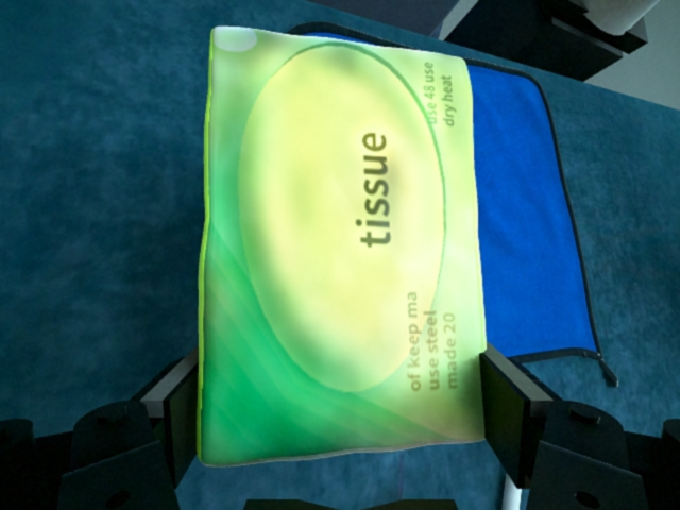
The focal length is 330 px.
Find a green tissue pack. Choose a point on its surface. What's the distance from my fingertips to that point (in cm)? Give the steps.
Where the fingertips would meet: pixel (344, 364), depth ≈ 11.5 cm
Green tissue pack: pixel (372, 269), depth ≈ 9.6 cm
Ahead = object depth - fingertip depth = 9.6 - 11.5 = -1.9 cm
Right of the fingertips ≈ 0.8 cm
Down from the fingertips ≈ -3.4 cm
Straight-line distance = √(ahead² + right² + down²) = √((-1.9)² + 0.8² + (-3.4)²) = 4.0 cm
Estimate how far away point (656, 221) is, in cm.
40.9
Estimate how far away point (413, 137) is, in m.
0.11
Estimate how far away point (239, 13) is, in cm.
24.2
